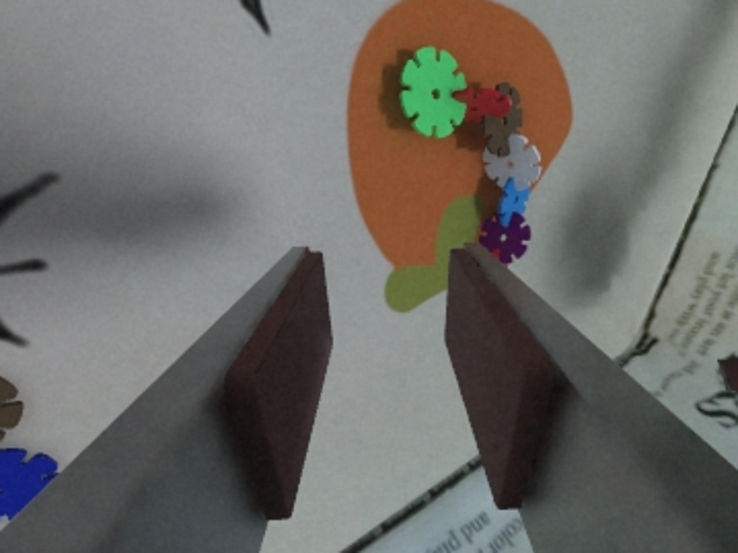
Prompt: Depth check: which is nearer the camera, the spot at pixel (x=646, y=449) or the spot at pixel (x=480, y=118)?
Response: The spot at pixel (x=646, y=449).

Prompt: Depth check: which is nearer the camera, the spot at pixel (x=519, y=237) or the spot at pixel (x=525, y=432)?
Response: The spot at pixel (x=525, y=432).

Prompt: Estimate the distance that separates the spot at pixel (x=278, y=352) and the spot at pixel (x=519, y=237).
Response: Approx. 0.185 metres.

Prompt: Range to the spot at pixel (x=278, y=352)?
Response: Approx. 0.040 metres.

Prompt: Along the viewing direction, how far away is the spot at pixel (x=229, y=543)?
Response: Approx. 0.031 metres.

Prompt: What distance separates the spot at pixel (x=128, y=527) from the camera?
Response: Approx. 0.020 metres.

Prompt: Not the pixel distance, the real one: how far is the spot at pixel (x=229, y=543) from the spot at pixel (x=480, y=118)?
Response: Approx. 0.182 metres.

